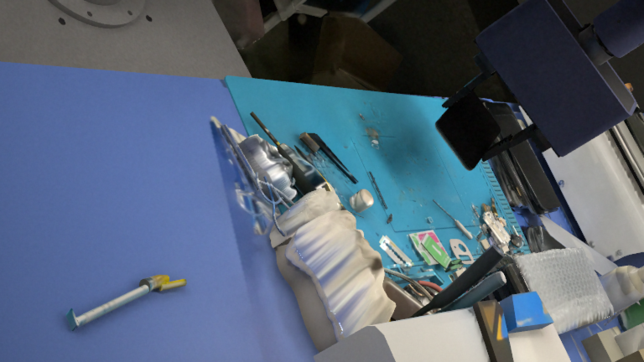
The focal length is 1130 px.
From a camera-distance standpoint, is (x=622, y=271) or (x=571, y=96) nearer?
(x=571, y=96)

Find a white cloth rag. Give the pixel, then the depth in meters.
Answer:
(334,307), 0.926 meters

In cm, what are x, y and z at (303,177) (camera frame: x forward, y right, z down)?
(101.3, -1.6, -0.3)

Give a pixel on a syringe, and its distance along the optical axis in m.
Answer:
(71,318), 0.755 m

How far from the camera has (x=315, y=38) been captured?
278.5 centimetres

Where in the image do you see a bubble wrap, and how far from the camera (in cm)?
(589, 302), 121.1 cm

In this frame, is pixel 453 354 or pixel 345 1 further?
pixel 345 1

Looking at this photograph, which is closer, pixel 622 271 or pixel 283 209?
pixel 283 209

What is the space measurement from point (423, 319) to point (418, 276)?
22.9 cm

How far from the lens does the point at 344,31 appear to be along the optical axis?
96.45 inches

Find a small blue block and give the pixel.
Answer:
(528, 318)

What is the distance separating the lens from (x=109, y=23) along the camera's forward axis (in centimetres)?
165.2

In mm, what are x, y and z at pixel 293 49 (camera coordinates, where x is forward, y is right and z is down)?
(2681, -67, -314)

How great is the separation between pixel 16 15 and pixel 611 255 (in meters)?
0.846

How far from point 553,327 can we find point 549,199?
391 millimetres

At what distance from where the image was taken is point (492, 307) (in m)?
0.935

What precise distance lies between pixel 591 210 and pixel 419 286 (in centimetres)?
44.2

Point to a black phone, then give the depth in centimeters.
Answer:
(474, 128), 119.2 centimeters

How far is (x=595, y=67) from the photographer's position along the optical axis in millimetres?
1090

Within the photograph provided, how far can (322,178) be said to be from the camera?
3.346ft

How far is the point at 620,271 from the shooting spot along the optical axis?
1264 millimetres

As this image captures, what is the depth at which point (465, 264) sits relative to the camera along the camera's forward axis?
1182mm
